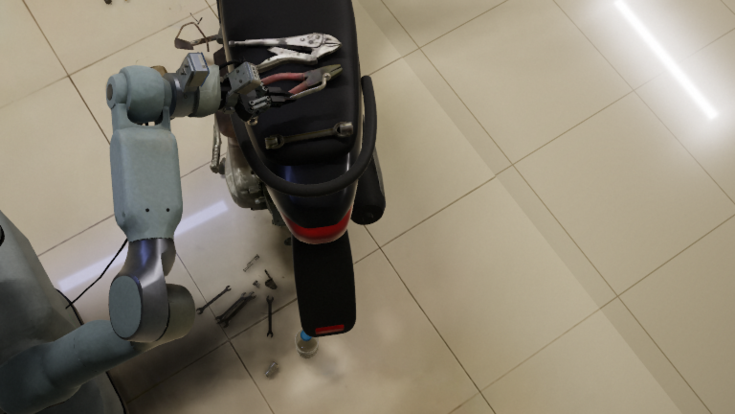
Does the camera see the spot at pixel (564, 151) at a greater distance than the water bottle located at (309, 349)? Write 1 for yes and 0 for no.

1

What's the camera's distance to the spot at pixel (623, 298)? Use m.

Roughly 2.32m.

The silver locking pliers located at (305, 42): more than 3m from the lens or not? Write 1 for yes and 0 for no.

0

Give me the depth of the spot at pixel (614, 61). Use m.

Roughly 2.64m.

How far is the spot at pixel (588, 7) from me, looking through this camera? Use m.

Roughly 2.72m.

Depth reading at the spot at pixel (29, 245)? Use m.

Roughly 1.63m.

